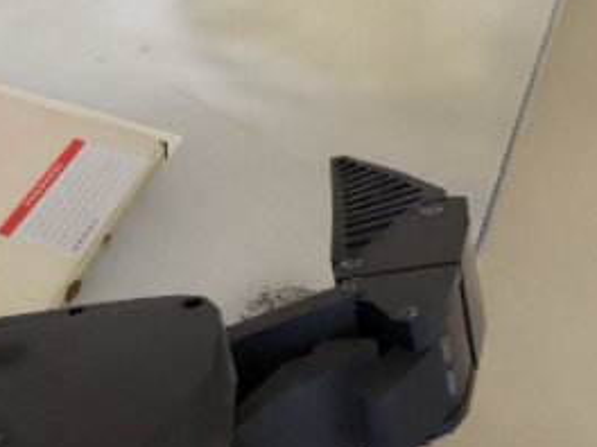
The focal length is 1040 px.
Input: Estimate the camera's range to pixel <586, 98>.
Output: Around 180.9 cm.
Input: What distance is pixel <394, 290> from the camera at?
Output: About 20.1 cm from the camera.
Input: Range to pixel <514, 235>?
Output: Maybe 156.2 cm.
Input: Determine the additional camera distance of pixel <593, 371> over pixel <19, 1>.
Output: 84.3 cm behind.
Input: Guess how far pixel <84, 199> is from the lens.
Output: Maybe 43.7 cm.
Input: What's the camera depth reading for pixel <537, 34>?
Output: It's about 57.3 cm away.
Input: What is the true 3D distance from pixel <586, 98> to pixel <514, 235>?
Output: I'd say 37.0 cm.
